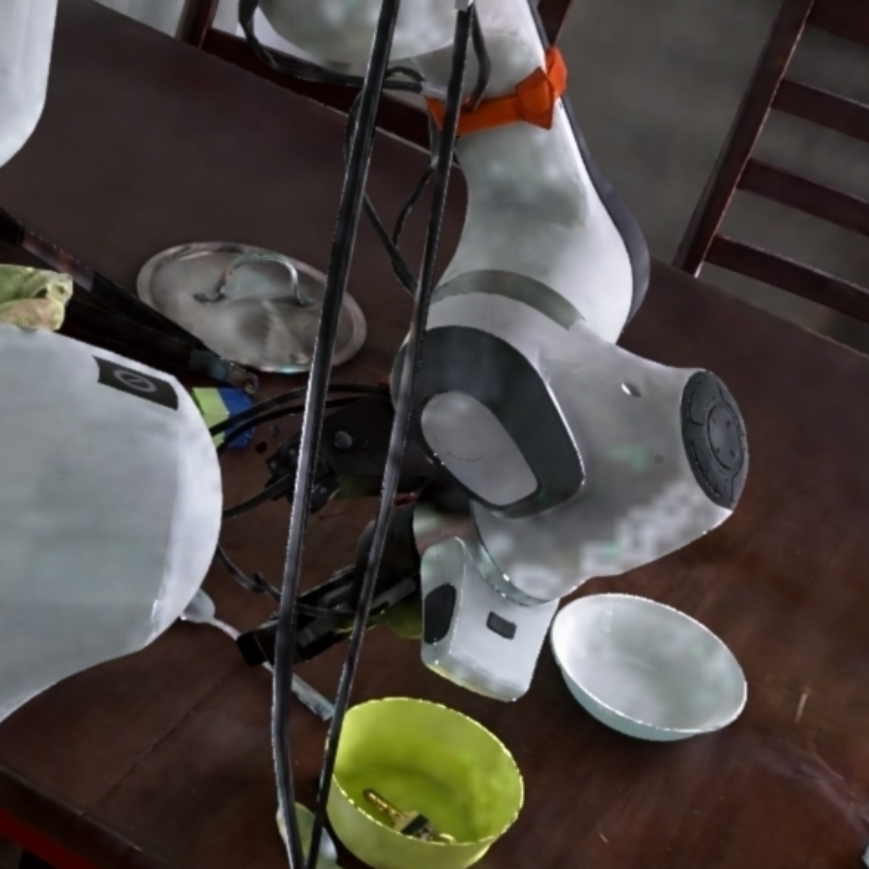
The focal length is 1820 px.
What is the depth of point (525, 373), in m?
0.866
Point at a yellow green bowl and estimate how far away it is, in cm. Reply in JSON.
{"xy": [383, 750], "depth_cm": 111.7}
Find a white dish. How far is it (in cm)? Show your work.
Location: (645, 665)
Edge pixels: (552, 623), (737, 715)
Size in pixels = √((737 - 552)² + (715 - 623)²) = 207 px
Physical size ≈ 13.5 cm
Depth = focal length × physical size / size in pixels = 1820 × 13.5 / 207 = 118.7 cm
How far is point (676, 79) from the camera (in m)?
2.262
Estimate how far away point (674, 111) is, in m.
2.283
